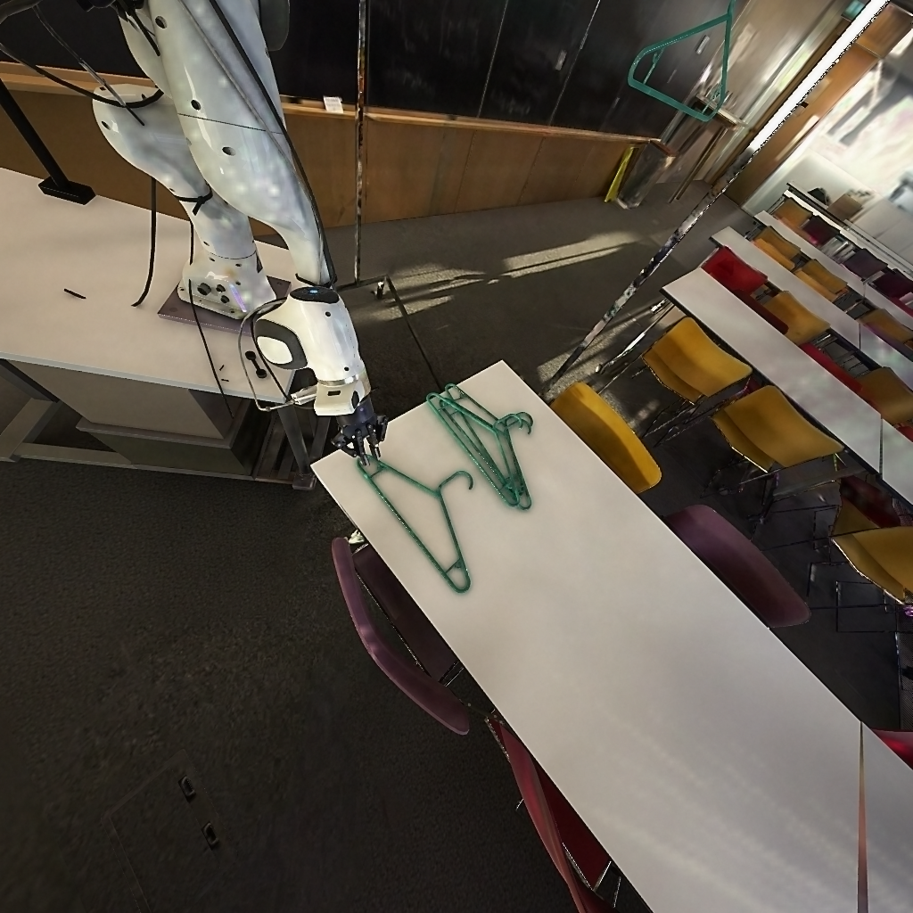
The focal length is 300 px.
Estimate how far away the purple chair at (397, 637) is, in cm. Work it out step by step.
Physical span: about 45.0 cm
Opposite edges: (331, 550), (468, 729)
Span in the image = sqrt((468 - 331)^2 + (729 - 550)^2) = 225 px
Depth = focal length * physical span / span in the image = 300 * 45.0 / 225 = 60.0 cm
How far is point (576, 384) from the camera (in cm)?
114.4
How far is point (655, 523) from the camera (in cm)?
95.0
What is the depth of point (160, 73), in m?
0.43
